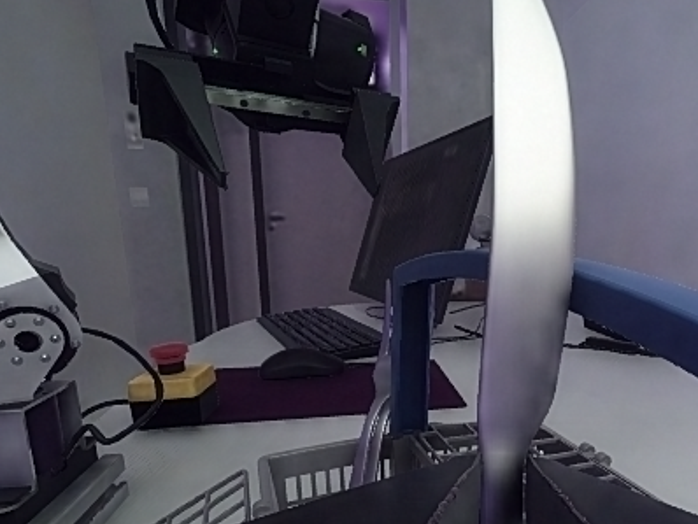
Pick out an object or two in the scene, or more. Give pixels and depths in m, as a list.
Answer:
- mouse (270, 368): 0.789 m

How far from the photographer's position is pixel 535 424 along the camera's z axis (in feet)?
0.336

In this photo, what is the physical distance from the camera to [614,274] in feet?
0.343

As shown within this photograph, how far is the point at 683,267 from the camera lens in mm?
1031

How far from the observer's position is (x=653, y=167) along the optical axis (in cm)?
118.1

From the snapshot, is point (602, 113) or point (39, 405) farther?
point (602, 113)

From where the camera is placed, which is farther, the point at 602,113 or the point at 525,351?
the point at 602,113

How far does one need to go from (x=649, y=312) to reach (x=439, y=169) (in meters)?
1.042

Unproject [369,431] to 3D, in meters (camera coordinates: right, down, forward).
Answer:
(0.011, 0.086, 0.258)

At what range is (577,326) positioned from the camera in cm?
114.6

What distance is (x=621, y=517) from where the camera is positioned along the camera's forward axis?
0.050 metres

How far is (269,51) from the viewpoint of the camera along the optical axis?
374 mm

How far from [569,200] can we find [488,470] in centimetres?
6.2

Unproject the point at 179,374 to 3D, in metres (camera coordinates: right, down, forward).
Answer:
(-0.184, 0.135, 0.644)

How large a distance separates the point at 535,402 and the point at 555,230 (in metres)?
0.038

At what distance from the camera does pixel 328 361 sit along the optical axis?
0.805 m

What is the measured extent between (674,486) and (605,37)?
1431 millimetres

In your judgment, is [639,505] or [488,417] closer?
[639,505]
